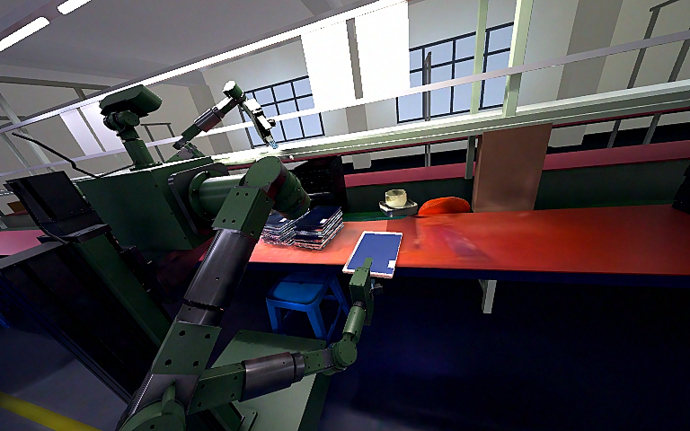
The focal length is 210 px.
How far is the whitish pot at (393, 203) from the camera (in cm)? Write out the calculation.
True span ≈ 18.3 cm
Edge pixels: (380, 204), (412, 201)
Apparent span = √((412 - 380)² + (204 - 201)²) = 32 px
Depth = focal length × true span / apparent span = 210 × 18.3 / 32 = 120.1 cm
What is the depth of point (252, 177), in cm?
41.8
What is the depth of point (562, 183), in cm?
118.1
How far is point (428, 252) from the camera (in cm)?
79.2
